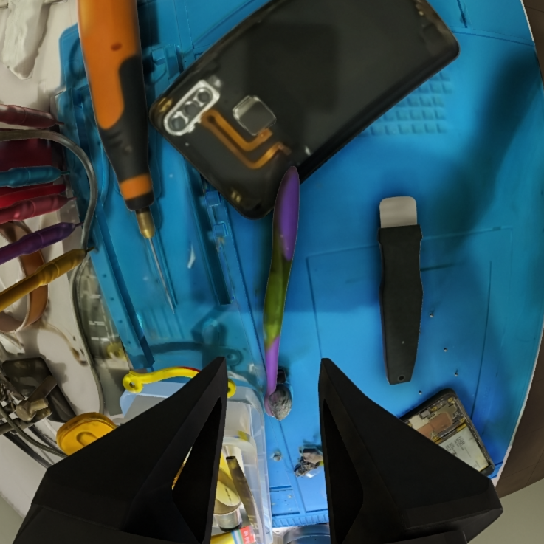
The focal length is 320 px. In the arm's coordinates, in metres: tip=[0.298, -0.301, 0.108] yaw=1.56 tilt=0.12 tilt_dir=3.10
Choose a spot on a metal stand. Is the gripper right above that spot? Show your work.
Metal stand: pixel (27, 383)
Where the gripper would land: (275, 301)
Offset right in the image ≈ -0.210 m
Offset up in the image ≈ -0.082 m
Image right, in the arm's axes = (cos(yaw), sin(yaw)) = (cos(1.56), sin(1.56)) = (0.011, 1.000)
Image up, in the arm's axes = (-sin(yaw), cos(yaw)) = (-1.000, 0.011)
Move = offset right * image right + offset up * image up = -0.210 * (0.011, 1.000) + (-0.082) * (-1.000, 0.011) = (0.080, -0.211) m
Goal = tip + move = (0.298, -0.301) + (0.080, -0.211) = (0.378, -0.512) m
Length of the move = sqrt(0.080^2 + (-0.211)^2) = 0.226 m
Lined up (within 0.02 m)? 0.226 >= 0.02, so no
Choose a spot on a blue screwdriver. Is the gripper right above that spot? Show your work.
Blue screwdriver: pixel (32, 174)
Where the gripper would land: (275, 301)
Offset right in the image ≈ -0.116 m
Offset up in the image ≈ 0.076 m
Image right, in the arm's axes = (cos(yaw), sin(yaw)) = (cos(1.56), sin(1.56)) = (0.011, 1.000)
Image up, in the arm's axes = (-sin(yaw), cos(yaw)) = (-1.000, 0.011)
Move = offset right * image right + offset up * image up = -0.116 * (0.011, 1.000) + 0.076 * (-1.000, 0.011) = (-0.077, -0.115) m
Goal = tip + move = (0.298, -0.301) + (-0.077, -0.115) = (0.221, -0.416) m
Length of the move = sqrt((-0.077)^2 + (-0.115)^2) = 0.138 m
Lined up (within 0.02 m)? 0.138 >= 0.02, so no
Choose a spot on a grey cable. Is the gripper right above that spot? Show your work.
Grey cable: pixel (1, 135)
Where the gripper would land: (275, 301)
Offset right in the image ≈ -0.109 m
Offset up in the image ≈ 0.093 m
Image right, in the arm's axes = (cos(yaw), sin(yaw)) = (cos(1.56), sin(1.56)) = (0.011, 1.000)
Image up, in the arm's axes = (-sin(yaw), cos(yaw)) = (-1.000, 0.011)
Move = offset right * image right + offset up * image up = -0.109 * (0.011, 1.000) + 0.093 * (-1.000, 0.011) = (-0.094, -0.108) m
Goal = tip + move = (0.298, -0.301) + (-0.094, -0.108) = (0.204, -0.409) m
Length of the move = sqrt((-0.094)^2 + (-0.108)^2) = 0.143 m
Lined up (within 0.02 m)? 0.143 >= 0.02, so no
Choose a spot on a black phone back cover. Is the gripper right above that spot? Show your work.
Black phone back cover: pixel (304, 63)
Where the gripper would land: (275, 301)
Offset right in the image ≈ 0.012 m
Offset up in the image ≈ 0.126 m
Image right, in the arm's axes = (cos(yaw), sin(yaw)) = (cos(1.56), sin(1.56)) = (0.011, 1.000)
Image up, in the arm's axes = (-sin(yaw), cos(yaw)) = (-1.000, 0.011)
Move = offset right * image right + offset up * image up = 0.012 * (0.011, 1.000) + 0.126 * (-1.000, 0.011) = (-0.126, 0.013) m
Goal = tip + move = (0.298, -0.301) + (-0.126, 0.013) = (0.172, -0.288) m
Length of the move = sqrt((-0.126)^2 + 0.013^2) = 0.127 m
Lined up (within 0.02 m)? 0.127 >= 0.02, so no
